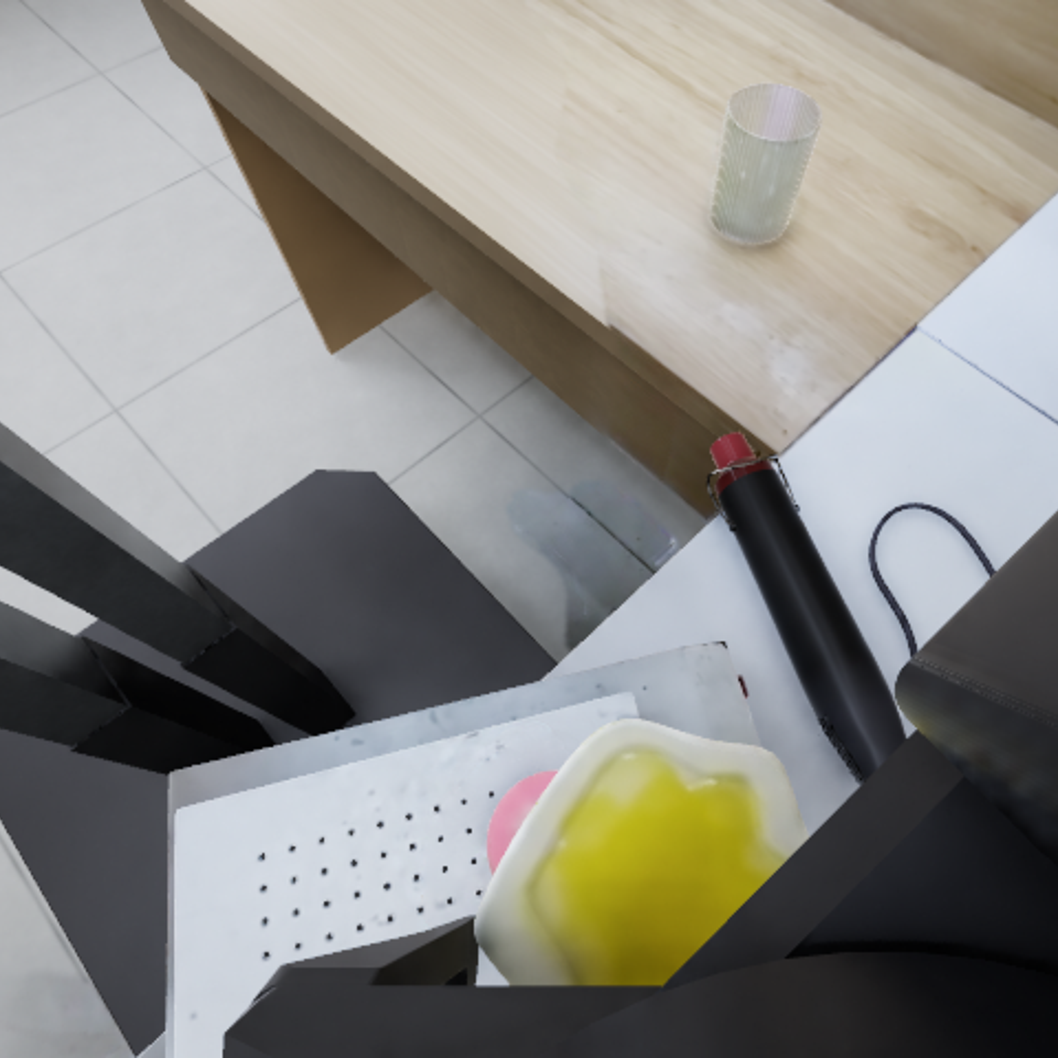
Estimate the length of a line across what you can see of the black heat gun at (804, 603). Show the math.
True size ≈ 4.2 cm
Edge pixels: (771, 619), (837, 588)
Size in pixels = √((837 − 771)² + (619 − 588)²) = 73 px
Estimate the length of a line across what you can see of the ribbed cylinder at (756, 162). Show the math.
True size ≈ 6.7 cm
Edge pixels: (718, 156), (806, 171)
Size in pixels = √((806 − 718)² + (171 − 156)²) = 89 px
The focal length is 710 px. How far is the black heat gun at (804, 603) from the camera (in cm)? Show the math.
Distance from the camera = focal length × true size / size in pixels = 710 × 4.2 / 73 = 40.8 cm
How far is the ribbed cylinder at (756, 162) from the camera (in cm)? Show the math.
Distance from the camera = focal length × true size / size in pixels = 710 × 6.7 / 89 = 53.4 cm
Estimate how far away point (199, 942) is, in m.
0.229
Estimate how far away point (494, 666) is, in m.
0.939
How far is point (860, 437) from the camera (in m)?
0.503
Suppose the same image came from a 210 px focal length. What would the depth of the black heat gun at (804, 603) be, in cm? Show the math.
Distance from the camera = focal length × true size / size in pixels = 210 × 4.2 / 73 = 12.1 cm
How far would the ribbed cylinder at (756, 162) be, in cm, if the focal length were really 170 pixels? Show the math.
Distance from the camera = focal length × true size / size in pixels = 170 × 6.7 / 89 = 12.8 cm
